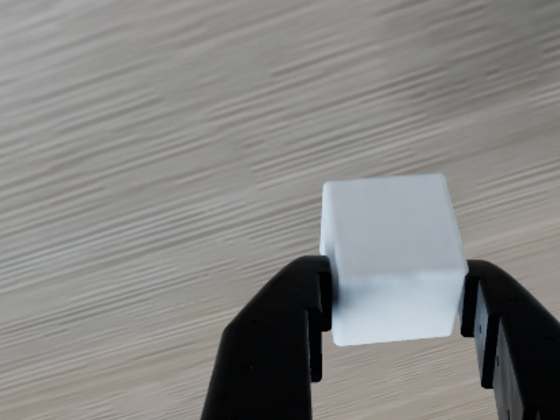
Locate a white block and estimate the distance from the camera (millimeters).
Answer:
(392, 275), 147 millimeters

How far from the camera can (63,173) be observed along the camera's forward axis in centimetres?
18.8

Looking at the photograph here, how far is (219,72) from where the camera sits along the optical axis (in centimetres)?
17.2

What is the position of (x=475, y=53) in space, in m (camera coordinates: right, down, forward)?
(0.034, -0.027, 0.173)

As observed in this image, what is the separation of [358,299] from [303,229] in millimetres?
59

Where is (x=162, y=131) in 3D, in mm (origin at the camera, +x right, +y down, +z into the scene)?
(-21, -14, 182)

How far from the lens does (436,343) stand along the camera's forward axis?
9.79 inches

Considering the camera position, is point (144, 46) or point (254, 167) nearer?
point (144, 46)

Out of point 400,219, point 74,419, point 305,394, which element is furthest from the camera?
point 74,419

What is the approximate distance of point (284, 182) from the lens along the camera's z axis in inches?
7.71

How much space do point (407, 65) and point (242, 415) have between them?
7.8 centimetres

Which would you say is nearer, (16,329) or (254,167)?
(254,167)

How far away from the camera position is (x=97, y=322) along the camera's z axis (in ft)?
0.748

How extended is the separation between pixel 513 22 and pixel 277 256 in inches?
2.93

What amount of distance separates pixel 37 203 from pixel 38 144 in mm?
17

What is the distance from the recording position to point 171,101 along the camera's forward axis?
17.6 centimetres

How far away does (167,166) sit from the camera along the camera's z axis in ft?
0.621

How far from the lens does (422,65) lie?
0.174 m
